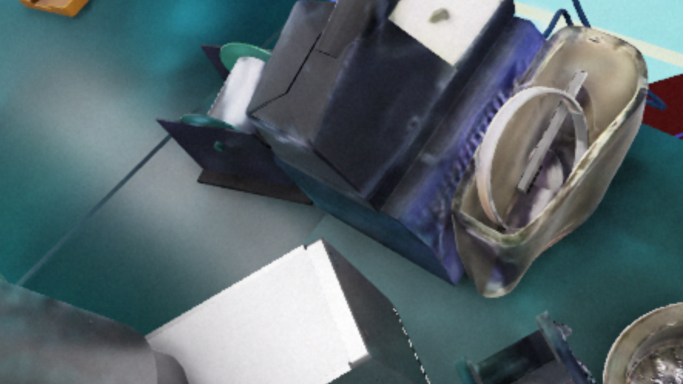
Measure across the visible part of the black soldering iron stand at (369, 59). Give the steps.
True size ≈ 9.7 cm
Edges: (293, 7), (447, 113)
Size in the image = √((447 − 293)² + (113 − 7)²) = 187 px
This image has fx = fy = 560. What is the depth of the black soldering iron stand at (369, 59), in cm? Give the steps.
Depth = focal length × true size / size in the image = 560 × 9.7 / 187 = 29.0 cm
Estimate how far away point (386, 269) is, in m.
0.375
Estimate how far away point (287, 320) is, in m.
0.172
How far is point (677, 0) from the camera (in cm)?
132.9
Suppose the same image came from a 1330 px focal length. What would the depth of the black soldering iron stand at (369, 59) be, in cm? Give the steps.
Depth = focal length × true size / size in the image = 1330 × 9.7 / 187 = 69.0 cm
